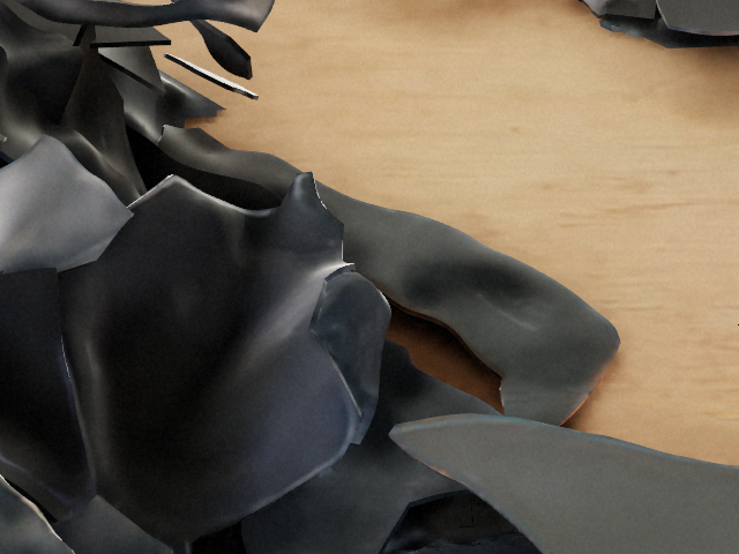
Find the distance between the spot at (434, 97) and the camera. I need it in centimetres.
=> approximately 47.3 cm
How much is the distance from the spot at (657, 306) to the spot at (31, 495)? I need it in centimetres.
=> approximately 17.1 cm
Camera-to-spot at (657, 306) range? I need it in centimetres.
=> approximately 41.2 cm
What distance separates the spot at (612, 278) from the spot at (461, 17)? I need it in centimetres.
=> approximately 11.8 cm
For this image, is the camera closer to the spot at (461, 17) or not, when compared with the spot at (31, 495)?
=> no
